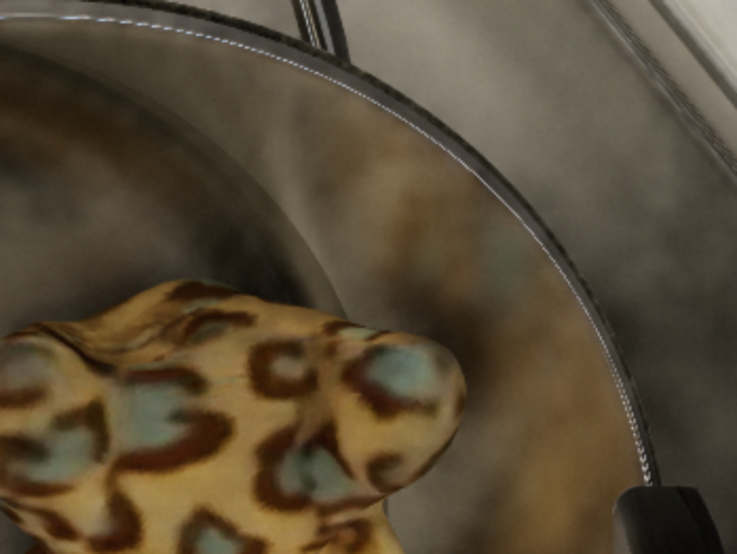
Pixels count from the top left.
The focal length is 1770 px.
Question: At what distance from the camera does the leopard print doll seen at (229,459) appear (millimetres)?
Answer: Approx. 180 mm

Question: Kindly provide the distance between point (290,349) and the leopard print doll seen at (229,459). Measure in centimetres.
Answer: Approx. 1.3 cm

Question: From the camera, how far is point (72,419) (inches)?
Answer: Approx. 6.9 in

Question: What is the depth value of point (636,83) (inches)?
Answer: Approx. 7.8 in

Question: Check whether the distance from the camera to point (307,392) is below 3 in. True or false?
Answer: False

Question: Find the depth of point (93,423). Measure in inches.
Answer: Approx. 6.9 in

